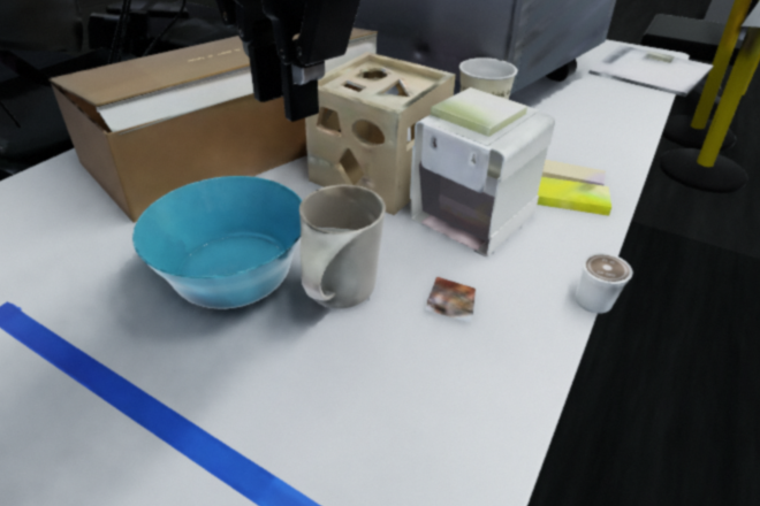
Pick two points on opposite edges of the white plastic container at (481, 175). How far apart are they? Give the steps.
Real size: about 16.0 cm
Edge pixels: (412, 160), (538, 188)
Size in pixels = sqrt((538 - 412)^2 + (188 - 160)^2) = 129 px
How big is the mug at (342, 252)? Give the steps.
Real size: about 12.6 cm
Edge pixels: (342, 185), (342, 309)
Size in pixels = 309 - 185 = 124 px
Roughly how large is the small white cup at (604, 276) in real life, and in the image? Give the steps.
Real size: about 6.2 cm
Edge pixels: (597, 312), (610, 254)
Size in pixels = sqrt((610 - 597)^2 + (312 - 254)^2) = 59 px
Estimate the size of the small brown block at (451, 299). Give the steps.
Real size: about 4.5 cm
Edge pixels: (430, 293), (474, 306)
Size in pixels = sqrt((474 - 430)^2 + (306 - 293)^2) = 46 px
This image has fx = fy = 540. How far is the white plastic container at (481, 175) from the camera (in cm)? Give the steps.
Depth = focal length * real size / size in pixels = 540 * 16.0 / 129 = 67.0 cm
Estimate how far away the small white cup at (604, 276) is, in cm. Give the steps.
Depth = focal length * real size / size in pixels = 540 * 6.2 / 59 = 56.7 cm
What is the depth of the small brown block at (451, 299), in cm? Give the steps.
Depth = focal length * real size / size in pixels = 540 * 4.5 / 46 = 52.8 cm
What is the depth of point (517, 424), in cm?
44.8
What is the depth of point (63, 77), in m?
0.695
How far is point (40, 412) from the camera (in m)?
0.449
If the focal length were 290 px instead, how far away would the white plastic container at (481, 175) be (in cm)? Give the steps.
Depth = focal length * real size / size in pixels = 290 * 16.0 / 129 = 36.0 cm
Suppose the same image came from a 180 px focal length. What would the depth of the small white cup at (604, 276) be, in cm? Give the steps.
Depth = focal length * real size / size in pixels = 180 * 6.2 / 59 = 18.9 cm
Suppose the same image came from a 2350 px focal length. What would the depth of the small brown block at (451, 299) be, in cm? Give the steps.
Depth = focal length * real size / size in pixels = 2350 * 4.5 / 46 = 229.9 cm
